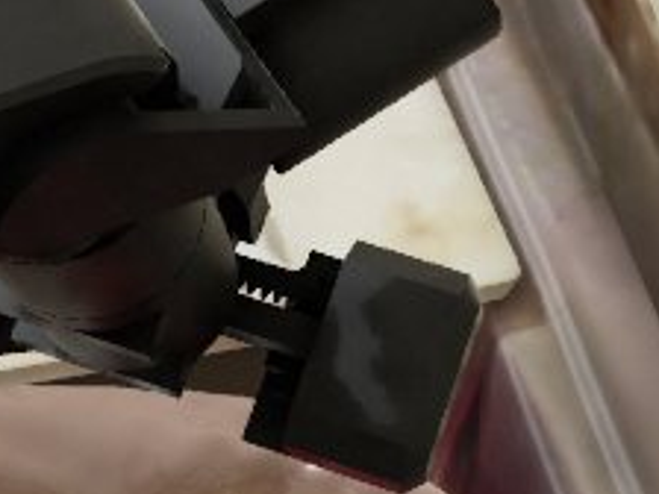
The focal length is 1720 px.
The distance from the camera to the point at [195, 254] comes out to 418 mm.
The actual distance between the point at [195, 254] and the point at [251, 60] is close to 75 mm.
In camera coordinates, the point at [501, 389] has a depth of 746 mm.
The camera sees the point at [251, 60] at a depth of 358 mm.
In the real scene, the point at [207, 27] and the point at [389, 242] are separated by 386 mm, point to point.
